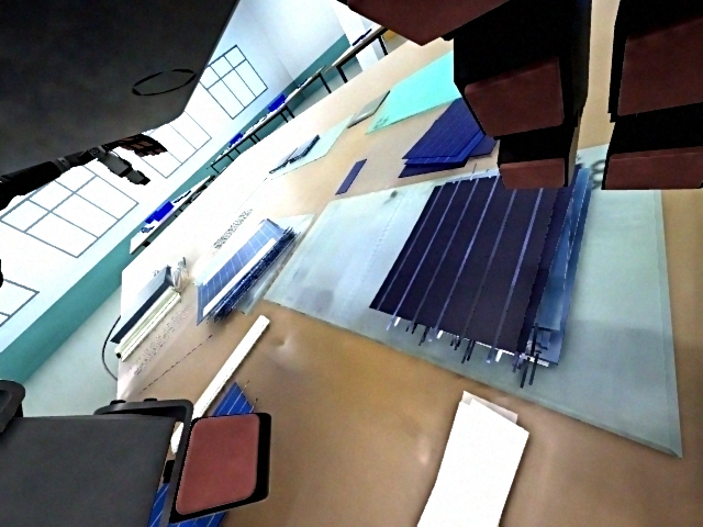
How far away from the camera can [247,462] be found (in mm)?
73

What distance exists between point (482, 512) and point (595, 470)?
5.7 cm

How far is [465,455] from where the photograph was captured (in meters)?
0.135

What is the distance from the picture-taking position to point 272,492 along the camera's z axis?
0.619 feet

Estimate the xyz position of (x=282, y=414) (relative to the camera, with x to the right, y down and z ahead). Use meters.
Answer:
(-0.067, 0.148, 0.228)

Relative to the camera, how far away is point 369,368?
0.207 meters

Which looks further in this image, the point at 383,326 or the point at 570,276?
the point at 383,326

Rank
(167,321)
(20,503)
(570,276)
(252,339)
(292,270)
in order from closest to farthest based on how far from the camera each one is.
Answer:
1. (20,503)
2. (570,276)
3. (252,339)
4. (292,270)
5. (167,321)

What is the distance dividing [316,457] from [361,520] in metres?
0.052

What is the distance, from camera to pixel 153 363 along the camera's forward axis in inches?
18.90

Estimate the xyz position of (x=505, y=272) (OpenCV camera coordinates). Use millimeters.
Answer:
(102, 6, 153)

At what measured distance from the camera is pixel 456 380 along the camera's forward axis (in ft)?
0.539

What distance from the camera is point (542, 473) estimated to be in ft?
0.390

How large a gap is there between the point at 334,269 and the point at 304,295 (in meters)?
0.055

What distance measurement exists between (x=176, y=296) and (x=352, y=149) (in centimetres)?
63.0

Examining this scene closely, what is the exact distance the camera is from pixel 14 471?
0.052 m

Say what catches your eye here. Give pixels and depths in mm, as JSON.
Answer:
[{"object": "blue solar panel", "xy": [261, 242], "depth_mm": 457}, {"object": "dark case", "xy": [164, 280], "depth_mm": 747}, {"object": "pale mat", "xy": [298, 225], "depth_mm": 486}, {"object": "white strip", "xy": [493, 457], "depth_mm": 128}]

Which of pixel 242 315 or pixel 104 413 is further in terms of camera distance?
pixel 242 315
